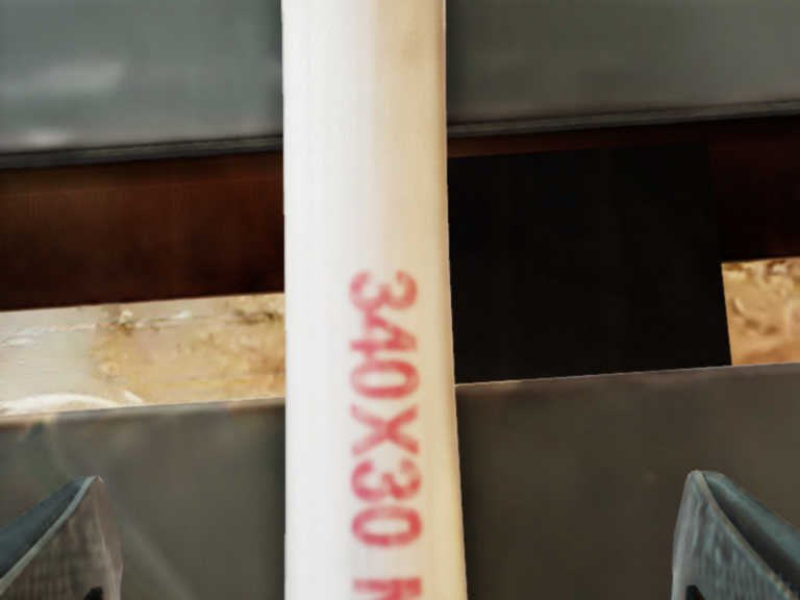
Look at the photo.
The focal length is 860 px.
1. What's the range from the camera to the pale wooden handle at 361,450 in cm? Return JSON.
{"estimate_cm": 15.0}
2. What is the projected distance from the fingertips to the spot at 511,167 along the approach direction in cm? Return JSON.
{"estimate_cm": 31.1}
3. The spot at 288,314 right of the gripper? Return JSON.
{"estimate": false}
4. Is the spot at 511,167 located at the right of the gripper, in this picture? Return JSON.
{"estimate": true}
